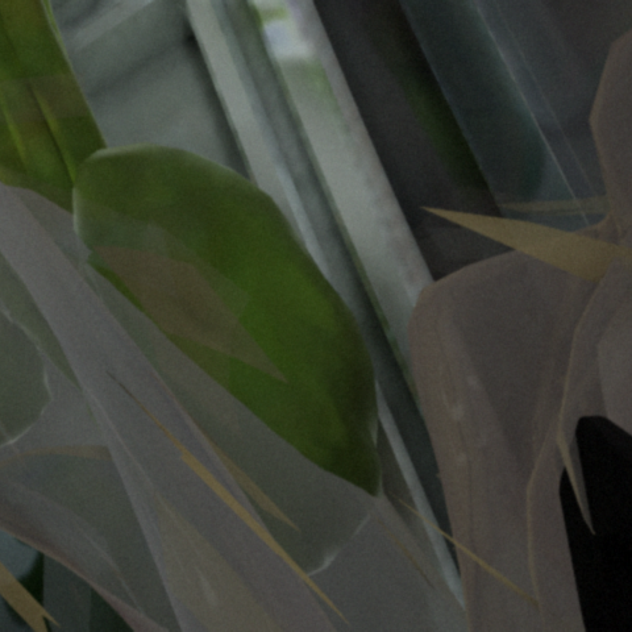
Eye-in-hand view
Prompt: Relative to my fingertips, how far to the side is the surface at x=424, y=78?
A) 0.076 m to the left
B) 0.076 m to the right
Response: B) 0.076 m to the right

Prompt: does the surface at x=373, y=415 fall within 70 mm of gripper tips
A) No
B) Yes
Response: A) No

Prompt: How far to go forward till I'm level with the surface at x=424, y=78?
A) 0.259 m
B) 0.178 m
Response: A) 0.259 m

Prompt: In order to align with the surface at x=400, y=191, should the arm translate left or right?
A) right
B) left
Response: A) right

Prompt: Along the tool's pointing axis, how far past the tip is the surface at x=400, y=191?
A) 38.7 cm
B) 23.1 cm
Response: B) 23.1 cm

